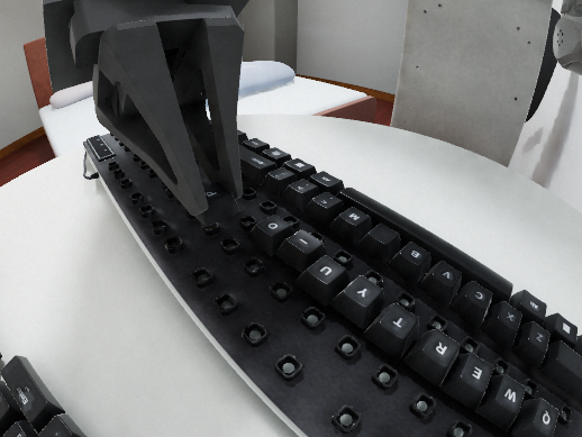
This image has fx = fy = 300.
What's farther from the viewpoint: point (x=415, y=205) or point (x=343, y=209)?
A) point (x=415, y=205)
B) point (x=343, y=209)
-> A)
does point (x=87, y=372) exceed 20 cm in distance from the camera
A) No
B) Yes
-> A)
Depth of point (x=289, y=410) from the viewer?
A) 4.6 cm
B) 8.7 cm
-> B)
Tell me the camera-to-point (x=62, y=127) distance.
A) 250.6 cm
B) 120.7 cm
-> B)
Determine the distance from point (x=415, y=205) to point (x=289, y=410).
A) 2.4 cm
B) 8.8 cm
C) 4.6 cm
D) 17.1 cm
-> D)
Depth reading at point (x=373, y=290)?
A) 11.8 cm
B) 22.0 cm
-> A)
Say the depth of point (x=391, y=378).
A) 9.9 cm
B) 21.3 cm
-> A)
